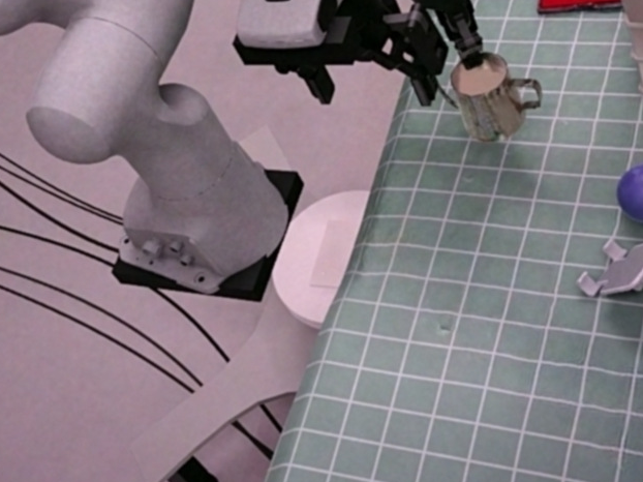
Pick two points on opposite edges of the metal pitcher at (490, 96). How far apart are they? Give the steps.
True size ≈ 10.0 cm
Opposite edges: (456, 65), (522, 125)
Apparent size = √((522 - 456)² + (125 - 65)²) = 89 px
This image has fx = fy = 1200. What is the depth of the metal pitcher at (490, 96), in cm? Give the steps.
Depth = focal length · true size / apparent size = 1200 · 10.0 / 89 = 134.8 cm
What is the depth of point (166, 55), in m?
1.240
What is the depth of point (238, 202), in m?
1.381
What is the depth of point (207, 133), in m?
1.312
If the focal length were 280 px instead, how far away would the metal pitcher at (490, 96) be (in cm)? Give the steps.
Depth = focal length · true size / apparent size = 280 · 10.0 / 89 = 31.5 cm
